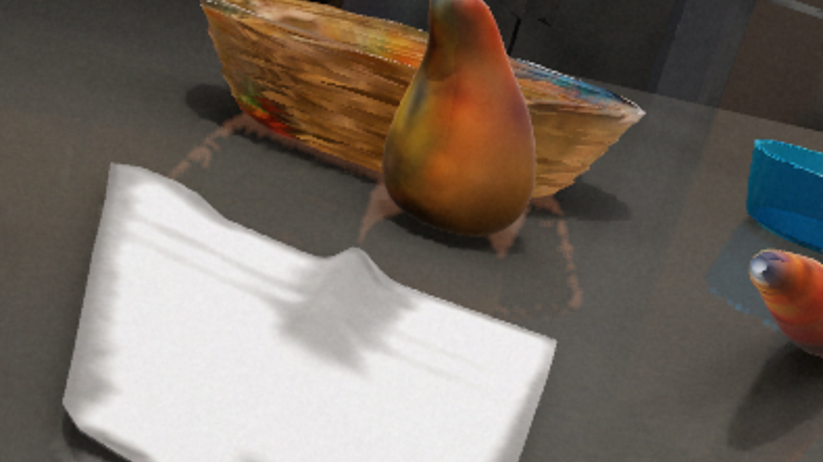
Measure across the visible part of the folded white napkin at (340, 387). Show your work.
Actual size ≈ 12.2 cm
Opposite edges: (83, 307), (522, 445)
Apparent size = √((522 - 83)² + (445 - 307)²) = 460 px
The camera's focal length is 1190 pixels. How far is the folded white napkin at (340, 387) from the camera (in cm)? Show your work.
Depth = focal length · actual size / apparent size = 1190 · 12.2 / 460 = 31.6 cm
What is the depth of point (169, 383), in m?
0.286
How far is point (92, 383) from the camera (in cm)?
27.5
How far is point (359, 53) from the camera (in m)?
0.529
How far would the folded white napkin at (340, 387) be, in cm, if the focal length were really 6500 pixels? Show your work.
Depth = focal length · actual size / apparent size = 6500 · 12.2 / 460 = 172.4 cm
